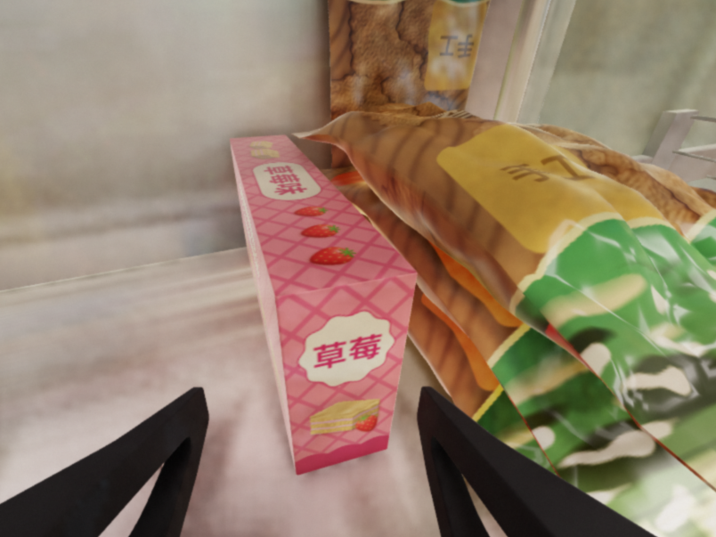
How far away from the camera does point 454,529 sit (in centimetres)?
8.3

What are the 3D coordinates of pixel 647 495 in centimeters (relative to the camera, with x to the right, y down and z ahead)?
(6.6, 5.3, 8.2)

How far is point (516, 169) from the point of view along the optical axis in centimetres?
11.3

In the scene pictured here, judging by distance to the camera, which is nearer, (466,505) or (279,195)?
(466,505)

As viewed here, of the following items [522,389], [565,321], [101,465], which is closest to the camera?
[101,465]

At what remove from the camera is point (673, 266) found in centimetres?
9.9

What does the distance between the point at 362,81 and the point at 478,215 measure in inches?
7.17

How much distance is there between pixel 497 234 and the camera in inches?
3.95

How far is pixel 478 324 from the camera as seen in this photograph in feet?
0.384

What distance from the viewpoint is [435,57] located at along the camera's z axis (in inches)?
10.14

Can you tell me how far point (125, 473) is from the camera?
6.1 centimetres

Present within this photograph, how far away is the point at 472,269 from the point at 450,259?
1.03 inches

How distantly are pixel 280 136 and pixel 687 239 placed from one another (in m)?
0.219

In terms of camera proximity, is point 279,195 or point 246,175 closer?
point 279,195

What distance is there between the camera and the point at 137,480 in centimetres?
6.5

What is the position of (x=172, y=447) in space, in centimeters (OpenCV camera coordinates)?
(-4.7, 4.5, 8.0)

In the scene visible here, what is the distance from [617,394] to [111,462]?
0.097m
